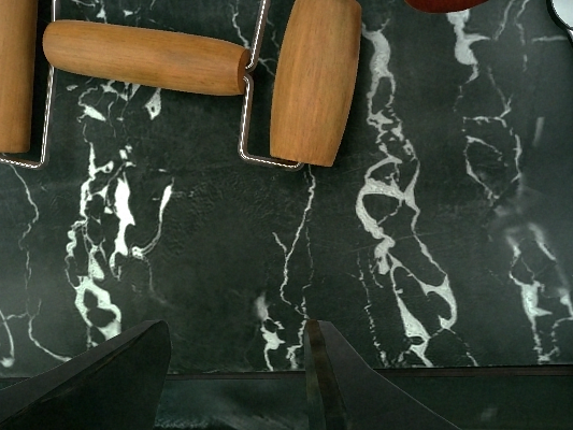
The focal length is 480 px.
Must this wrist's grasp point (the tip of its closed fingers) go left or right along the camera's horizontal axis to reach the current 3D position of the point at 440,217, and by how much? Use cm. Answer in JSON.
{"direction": "right", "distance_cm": 7.7}

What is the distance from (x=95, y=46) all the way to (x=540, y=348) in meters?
0.225

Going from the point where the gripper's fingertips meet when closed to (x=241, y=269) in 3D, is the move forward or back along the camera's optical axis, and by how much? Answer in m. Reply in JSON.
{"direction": "forward", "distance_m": 0.116}

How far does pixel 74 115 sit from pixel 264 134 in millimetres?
99

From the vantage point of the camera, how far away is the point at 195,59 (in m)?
0.192

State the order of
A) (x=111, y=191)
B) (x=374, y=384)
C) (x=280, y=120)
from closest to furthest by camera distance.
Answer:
(x=374, y=384), (x=280, y=120), (x=111, y=191)

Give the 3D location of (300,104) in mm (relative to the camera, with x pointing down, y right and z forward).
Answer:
(-41, 5, 179)

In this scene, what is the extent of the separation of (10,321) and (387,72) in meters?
0.240

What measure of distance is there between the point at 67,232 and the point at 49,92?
0.072 meters

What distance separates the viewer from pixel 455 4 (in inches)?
3.86

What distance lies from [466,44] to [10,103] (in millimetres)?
202

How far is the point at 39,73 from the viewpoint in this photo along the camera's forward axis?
243 millimetres

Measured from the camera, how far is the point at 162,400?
0.264 m

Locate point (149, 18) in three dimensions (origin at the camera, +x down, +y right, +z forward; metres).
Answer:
(-0.090, -0.063, 0.223)

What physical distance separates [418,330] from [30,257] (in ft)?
0.669

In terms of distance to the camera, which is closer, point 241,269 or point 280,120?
point 280,120

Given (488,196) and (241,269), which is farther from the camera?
(241,269)

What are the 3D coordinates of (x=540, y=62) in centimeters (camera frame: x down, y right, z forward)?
(-5.9, 9.8, 18.4)

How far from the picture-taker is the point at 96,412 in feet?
0.266

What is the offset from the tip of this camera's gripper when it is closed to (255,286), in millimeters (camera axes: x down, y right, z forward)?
(11, -3, 116)

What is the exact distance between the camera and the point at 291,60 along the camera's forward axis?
0.588 ft

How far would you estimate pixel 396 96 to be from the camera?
20.0 centimetres

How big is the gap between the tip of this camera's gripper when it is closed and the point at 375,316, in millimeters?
118

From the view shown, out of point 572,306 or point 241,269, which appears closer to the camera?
point 572,306

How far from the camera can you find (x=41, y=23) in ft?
0.782

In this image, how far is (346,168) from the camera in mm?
210

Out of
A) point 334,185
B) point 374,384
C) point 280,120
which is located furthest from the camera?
point 334,185
